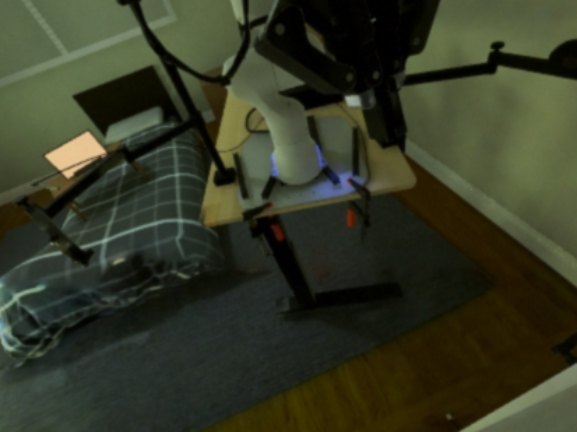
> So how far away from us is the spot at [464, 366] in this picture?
1.25 metres
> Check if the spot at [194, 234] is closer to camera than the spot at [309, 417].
No
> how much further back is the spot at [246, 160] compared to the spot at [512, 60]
0.38 metres
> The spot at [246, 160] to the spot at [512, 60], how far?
0.81 metres
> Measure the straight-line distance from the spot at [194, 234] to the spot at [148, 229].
0.29 metres
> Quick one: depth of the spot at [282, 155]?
0.82 metres
